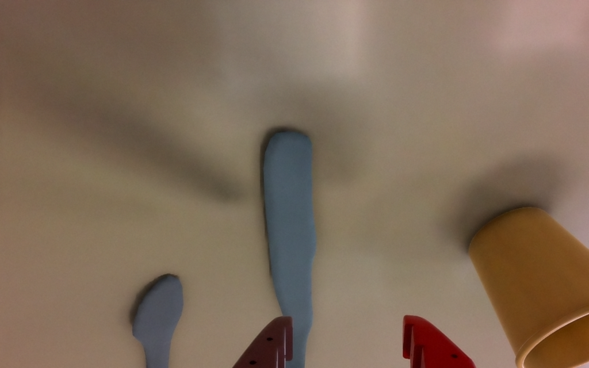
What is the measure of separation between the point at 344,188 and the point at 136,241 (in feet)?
0.23

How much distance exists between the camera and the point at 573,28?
0.13 metres

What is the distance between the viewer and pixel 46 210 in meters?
0.13

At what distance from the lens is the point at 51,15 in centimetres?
9.7

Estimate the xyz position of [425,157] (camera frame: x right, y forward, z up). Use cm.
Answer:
(4.4, 15.0, 0.9)

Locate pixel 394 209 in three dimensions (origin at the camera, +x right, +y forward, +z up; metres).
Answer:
(0.037, 0.165, -0.009)

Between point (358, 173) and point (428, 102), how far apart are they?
1.26 inches

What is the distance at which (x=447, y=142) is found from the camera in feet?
0.48

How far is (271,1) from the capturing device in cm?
10.5

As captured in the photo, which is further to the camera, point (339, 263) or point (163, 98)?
point (339, 263)

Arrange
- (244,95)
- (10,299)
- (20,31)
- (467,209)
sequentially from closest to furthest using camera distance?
(20,31)
(244,95)
(10,299)
(467,209)

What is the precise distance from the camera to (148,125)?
0.12 m

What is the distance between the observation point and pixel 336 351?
231mm

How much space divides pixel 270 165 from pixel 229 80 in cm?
2.9

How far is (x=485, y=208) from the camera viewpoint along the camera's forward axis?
0.580 ft

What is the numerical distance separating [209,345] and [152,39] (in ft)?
0.47

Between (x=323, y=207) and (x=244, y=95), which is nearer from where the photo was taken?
(x=244, y=95)
